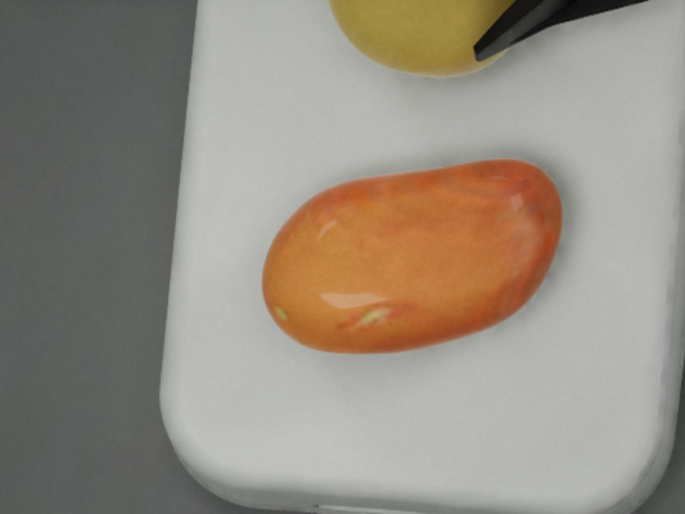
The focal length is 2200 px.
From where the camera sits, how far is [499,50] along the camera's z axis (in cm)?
75.0

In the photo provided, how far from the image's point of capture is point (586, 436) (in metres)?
0.786

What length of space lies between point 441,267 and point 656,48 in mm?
130

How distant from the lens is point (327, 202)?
0.748m

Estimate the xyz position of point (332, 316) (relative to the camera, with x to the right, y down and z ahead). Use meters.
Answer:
(-0.003, 0.020, 0.738)

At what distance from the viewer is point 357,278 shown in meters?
0.737

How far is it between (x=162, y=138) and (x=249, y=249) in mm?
119

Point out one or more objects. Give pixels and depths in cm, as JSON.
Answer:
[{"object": "orange oval fruit", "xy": [359, 300], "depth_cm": 73.6}]

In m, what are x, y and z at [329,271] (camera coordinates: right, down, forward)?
(-0.004, 0.005, 0.738)

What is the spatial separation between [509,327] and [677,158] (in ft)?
0.285

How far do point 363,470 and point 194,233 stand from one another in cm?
10.6

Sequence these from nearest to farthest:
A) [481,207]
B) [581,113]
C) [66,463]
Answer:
[481,207], [581,113], [66,463]

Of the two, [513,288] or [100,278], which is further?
[100,278]

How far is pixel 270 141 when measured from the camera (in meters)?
0.804

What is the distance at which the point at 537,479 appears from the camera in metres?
0.785

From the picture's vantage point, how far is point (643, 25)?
80.0 centimetres

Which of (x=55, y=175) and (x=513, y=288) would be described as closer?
(x=513, y=288)

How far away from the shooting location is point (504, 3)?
74.0 cm
